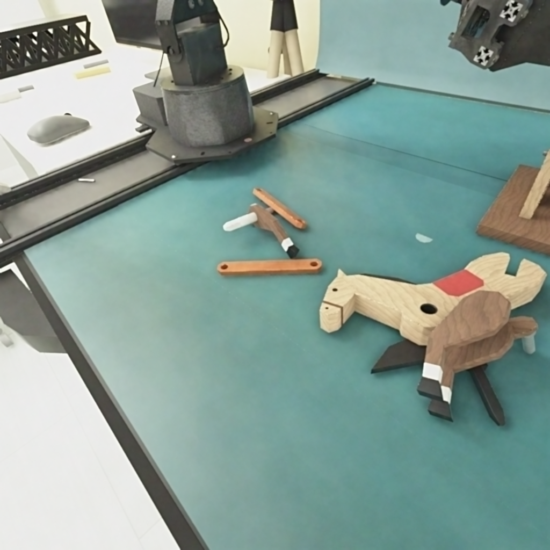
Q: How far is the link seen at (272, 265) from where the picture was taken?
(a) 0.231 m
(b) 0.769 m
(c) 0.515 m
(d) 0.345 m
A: (d) 0.345 m
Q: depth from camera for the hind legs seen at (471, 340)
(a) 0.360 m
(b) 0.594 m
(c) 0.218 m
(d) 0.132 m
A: (c) 0.218 m
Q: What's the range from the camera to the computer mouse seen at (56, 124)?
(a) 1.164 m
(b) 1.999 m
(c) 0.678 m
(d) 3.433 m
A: (c) 0.678 m
